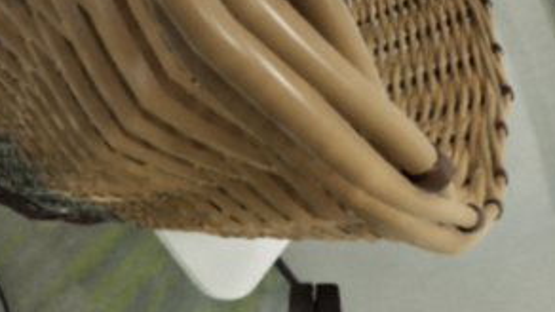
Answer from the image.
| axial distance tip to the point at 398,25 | 213 millimeters. |
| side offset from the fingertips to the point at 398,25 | Right: 70 millimeters. |
